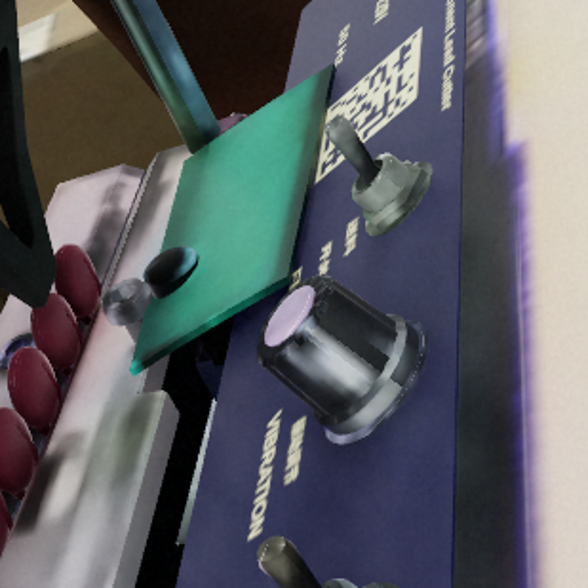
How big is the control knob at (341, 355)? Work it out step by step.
Actual span ≈ 2.6 cm
Edge pixels: (278, 304), (394, 397)
Span in the image = √((394 − 278)² + (397 − 304)²) = 149 px
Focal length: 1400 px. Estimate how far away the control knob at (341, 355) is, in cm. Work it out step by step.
Depth = focal length × actual span / span in the image = 1400 × 2.6 / 149 = 24.4 cm
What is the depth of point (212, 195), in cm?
35.9
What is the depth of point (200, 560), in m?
0.256
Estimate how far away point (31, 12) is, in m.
1.085
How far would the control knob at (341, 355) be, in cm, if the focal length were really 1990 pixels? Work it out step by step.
Depth = focal length × actual span / span in the image = 1990 × 2.6 / 149 = 34.7 cm
